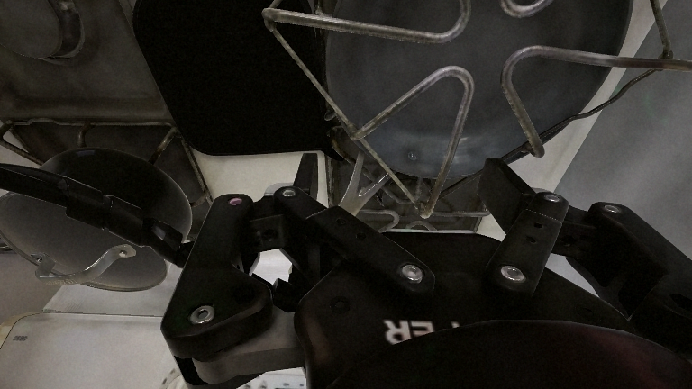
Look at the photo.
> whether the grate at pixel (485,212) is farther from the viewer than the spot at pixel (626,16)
yes
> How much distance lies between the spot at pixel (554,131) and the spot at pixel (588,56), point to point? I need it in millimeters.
I'd say 78 millimeters.
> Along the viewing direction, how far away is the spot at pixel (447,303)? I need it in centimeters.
It's about 7.7 centimeters away.
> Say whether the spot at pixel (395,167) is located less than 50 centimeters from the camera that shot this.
yes
